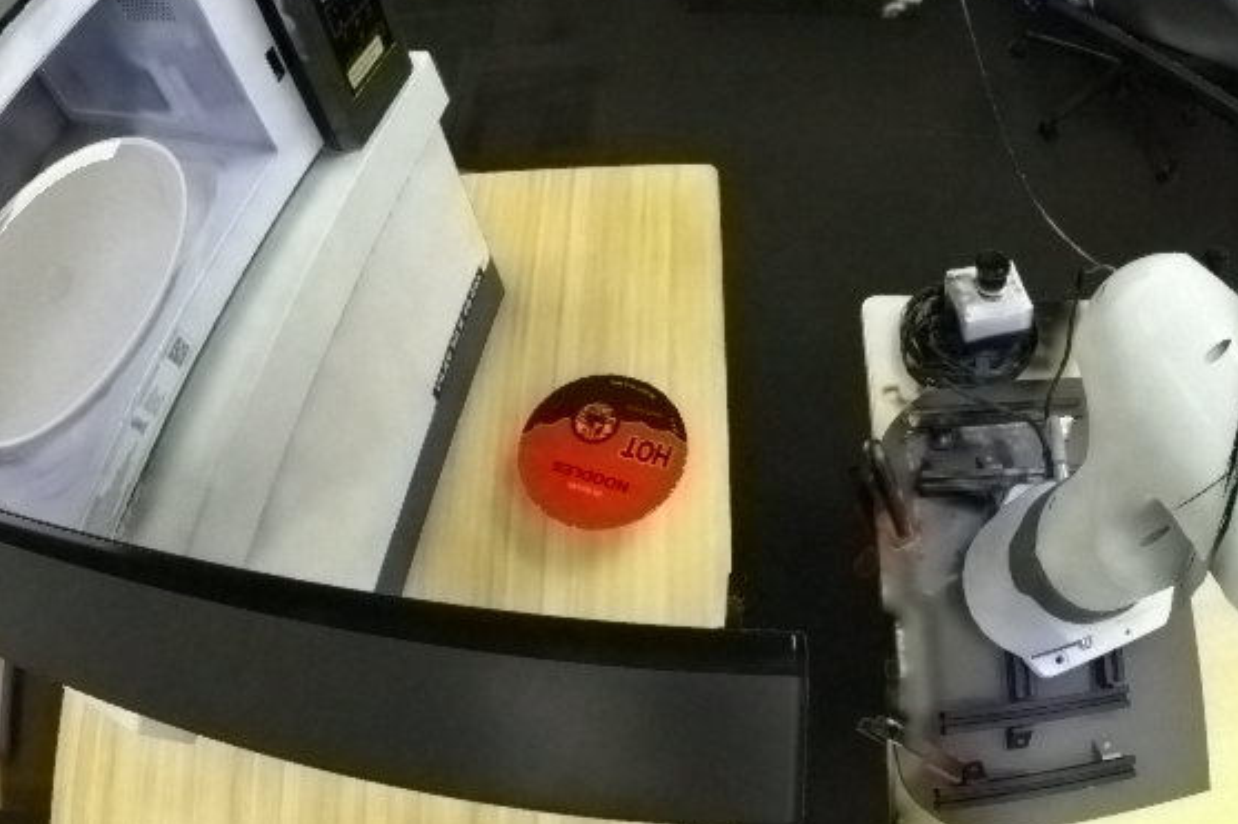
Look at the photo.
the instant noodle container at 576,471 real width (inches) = 6
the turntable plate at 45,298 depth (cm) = 38
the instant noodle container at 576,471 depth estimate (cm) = 62
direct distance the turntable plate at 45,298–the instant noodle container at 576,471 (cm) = 44
